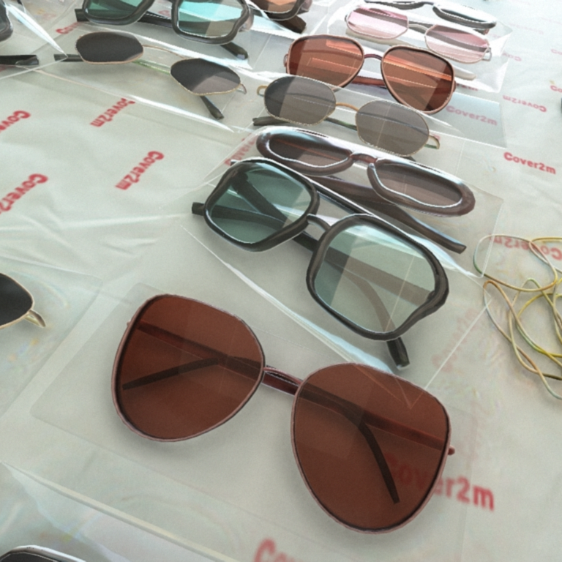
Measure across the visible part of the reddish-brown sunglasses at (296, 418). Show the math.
True size ≈ 13.6 cm
Edges: (120, 340), (439, 481)
Apparent size = √((439 − 120)² + (481 − 340)²) = 349 px
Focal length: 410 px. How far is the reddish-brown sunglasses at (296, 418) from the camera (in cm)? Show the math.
Distance from the camera = focal length × true size ÷ apparent size = 410 × 13.6 ÷ 349 = 16.0 cm
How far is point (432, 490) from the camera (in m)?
0.149
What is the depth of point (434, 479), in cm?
15.1
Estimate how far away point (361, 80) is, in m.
0.347
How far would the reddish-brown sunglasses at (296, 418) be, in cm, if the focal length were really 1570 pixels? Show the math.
Distance from the camera = focal length × true size ÷ apparent size = 1570 × 13.6 ÷ 349 = 61.2 cm
